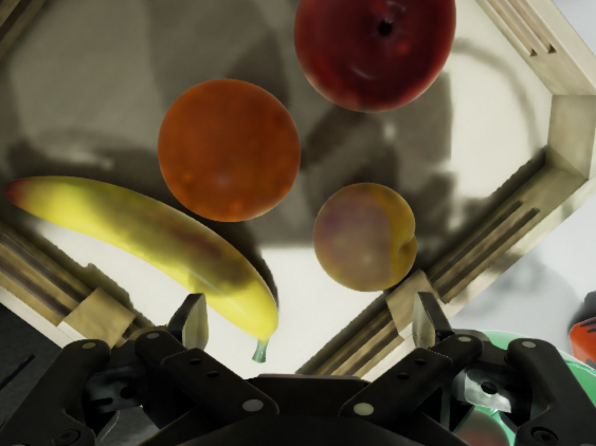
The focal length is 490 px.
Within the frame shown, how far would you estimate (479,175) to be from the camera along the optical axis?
294 millimetres

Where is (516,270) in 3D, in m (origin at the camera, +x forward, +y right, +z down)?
(0.314, 0.143, 0.031)

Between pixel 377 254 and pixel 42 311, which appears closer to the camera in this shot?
pixel 377 254

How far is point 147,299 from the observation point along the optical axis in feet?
1.043

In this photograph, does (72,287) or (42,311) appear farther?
(72,287)

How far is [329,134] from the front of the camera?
0.950 feet

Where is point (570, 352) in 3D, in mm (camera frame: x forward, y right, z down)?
(329, 190, 90)

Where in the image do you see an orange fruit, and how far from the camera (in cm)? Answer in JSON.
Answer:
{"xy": [256, 158], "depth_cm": 22.8}

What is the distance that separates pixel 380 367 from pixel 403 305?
0.039 meters

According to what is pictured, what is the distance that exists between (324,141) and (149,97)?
10.2cm

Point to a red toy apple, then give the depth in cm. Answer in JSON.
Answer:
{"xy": [345, 22], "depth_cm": 20.7}

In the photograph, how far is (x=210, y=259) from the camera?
27.2 cm

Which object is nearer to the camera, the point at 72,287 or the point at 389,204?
the point at 389,204

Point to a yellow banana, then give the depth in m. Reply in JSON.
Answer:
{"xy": [103, 212], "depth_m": 0.267}

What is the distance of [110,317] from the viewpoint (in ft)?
0.986

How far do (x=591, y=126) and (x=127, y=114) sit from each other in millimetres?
249

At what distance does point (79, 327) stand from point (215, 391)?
186 mm

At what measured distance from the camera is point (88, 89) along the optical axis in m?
0.286

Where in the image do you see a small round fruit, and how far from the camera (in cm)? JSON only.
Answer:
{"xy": [374, 217], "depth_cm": 25.1}

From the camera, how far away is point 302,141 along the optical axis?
0.954 ft

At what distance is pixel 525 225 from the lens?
0.259m
